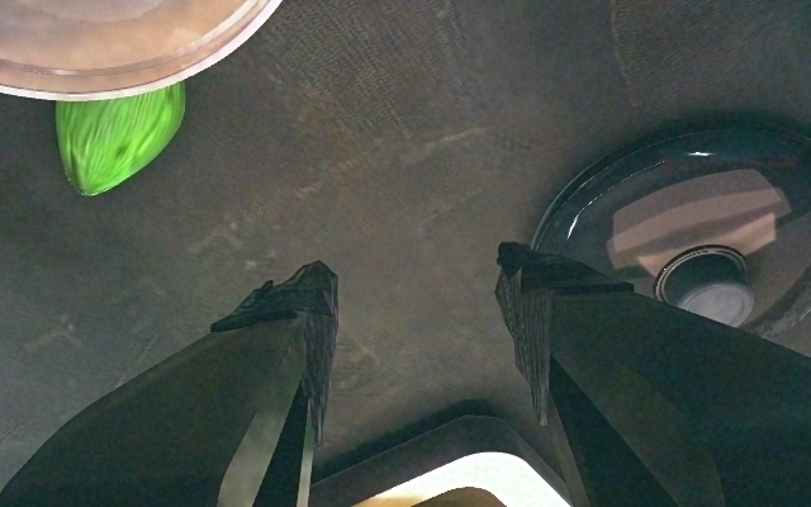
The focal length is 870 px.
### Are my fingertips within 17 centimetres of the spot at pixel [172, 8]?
yep

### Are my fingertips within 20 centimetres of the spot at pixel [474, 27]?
yep

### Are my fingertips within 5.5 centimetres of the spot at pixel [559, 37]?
nope

